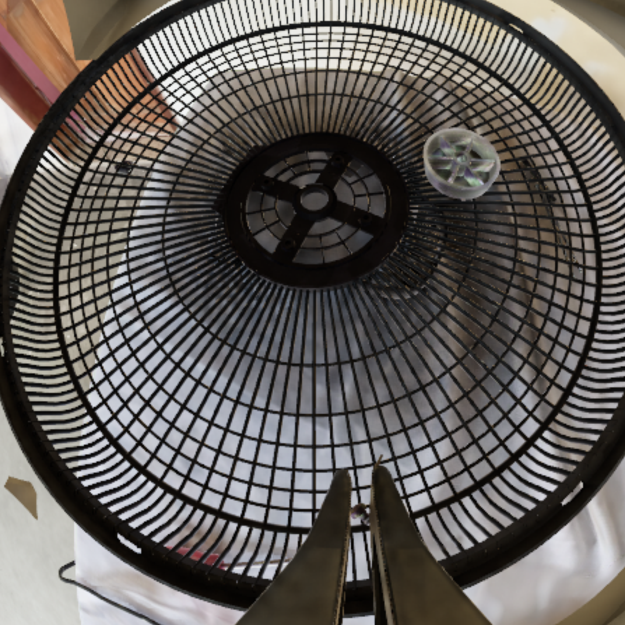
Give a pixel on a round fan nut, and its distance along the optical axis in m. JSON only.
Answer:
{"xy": [459, 153], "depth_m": 0.202}

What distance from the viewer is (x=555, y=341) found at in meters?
0.176

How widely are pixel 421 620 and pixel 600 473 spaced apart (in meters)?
0.131

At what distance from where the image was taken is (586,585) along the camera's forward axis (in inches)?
5.70

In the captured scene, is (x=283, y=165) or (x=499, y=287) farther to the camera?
(x=283, y=165)

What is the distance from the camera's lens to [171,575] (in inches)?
4.35

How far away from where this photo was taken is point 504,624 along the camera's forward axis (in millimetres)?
151

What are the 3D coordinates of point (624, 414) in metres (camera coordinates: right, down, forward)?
(0.147, 0.047, 0.113)

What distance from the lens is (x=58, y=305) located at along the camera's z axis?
0.205m

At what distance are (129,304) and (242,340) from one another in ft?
0.351

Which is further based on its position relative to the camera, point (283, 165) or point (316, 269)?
point (283, 165)

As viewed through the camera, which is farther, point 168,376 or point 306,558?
point 168,376

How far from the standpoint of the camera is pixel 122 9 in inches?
0.40

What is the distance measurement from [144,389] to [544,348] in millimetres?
288

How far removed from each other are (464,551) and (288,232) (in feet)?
0.658

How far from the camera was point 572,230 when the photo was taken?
21.9 centimetres

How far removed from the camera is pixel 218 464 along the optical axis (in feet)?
0.705

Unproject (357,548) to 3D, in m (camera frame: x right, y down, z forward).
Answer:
(0.026, 0.152, 0.187)
